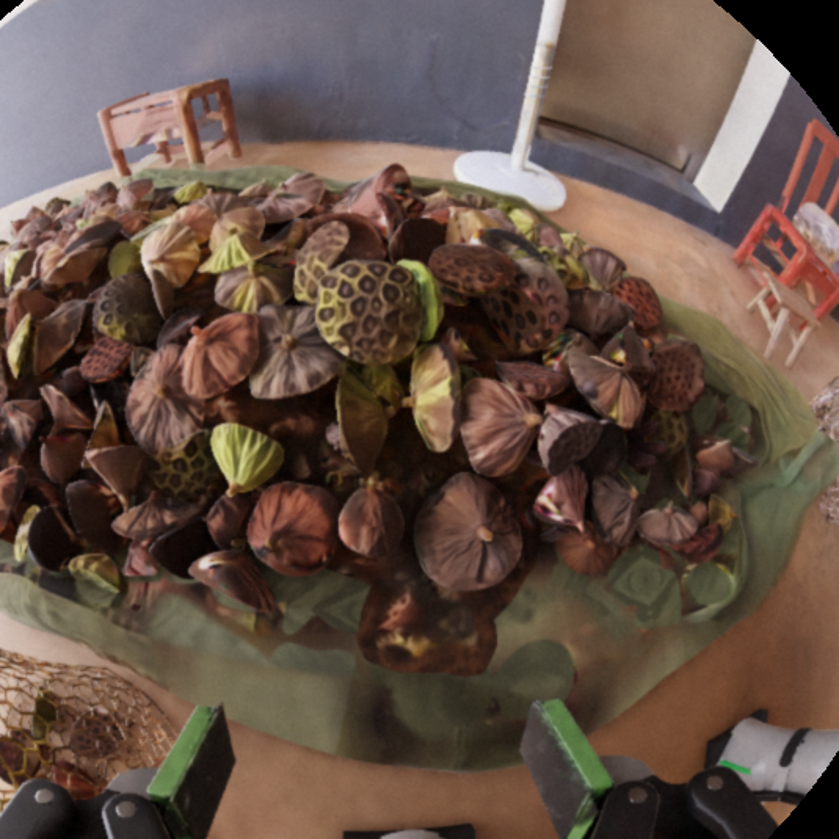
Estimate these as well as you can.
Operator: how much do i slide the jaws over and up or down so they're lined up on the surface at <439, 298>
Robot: 7.4 centimetres right and 22.9 centimetres up
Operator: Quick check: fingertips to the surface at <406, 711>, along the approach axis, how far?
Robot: 27.7 centimetres
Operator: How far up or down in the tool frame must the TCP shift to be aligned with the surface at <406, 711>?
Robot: 24.6 centimetres down
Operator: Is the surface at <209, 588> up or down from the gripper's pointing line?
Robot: Down
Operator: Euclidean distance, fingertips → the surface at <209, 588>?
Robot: 41.7 centimetres
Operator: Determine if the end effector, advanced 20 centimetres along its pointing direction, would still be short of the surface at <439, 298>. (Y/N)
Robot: Y
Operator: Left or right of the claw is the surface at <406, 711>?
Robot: Right
